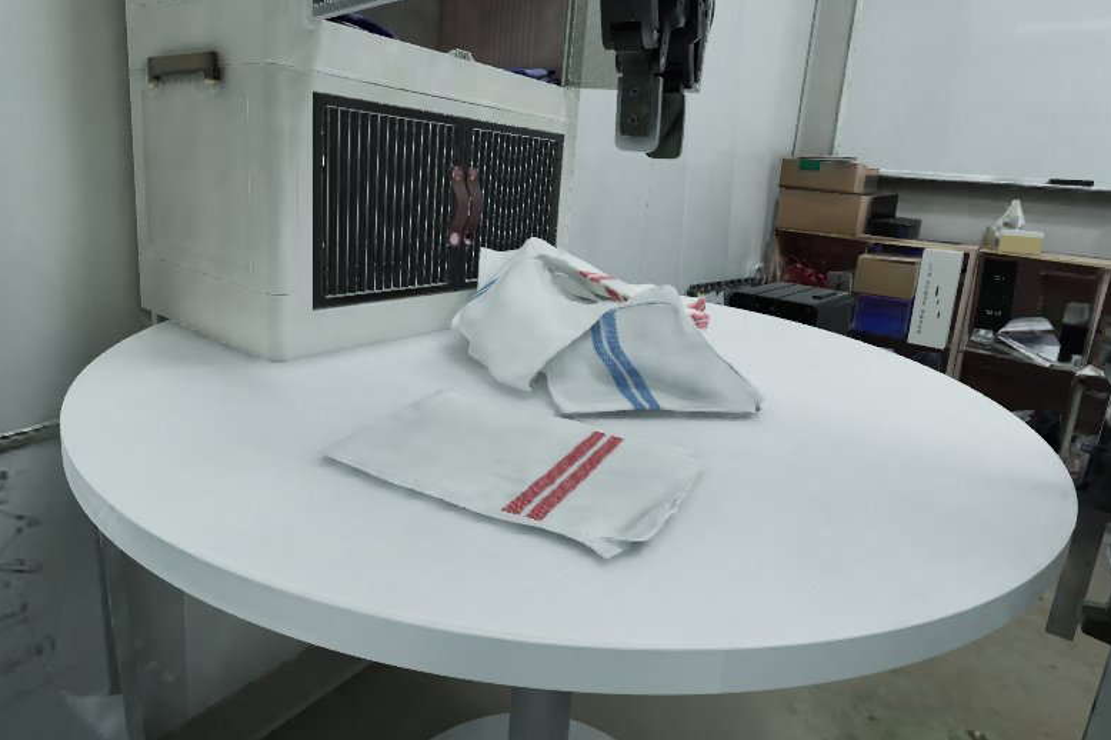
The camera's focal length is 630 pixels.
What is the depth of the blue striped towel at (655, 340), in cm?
54.7
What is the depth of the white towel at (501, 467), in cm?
43.0
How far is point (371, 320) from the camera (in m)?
0.672
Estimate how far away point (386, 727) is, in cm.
106.8
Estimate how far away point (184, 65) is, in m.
0.609
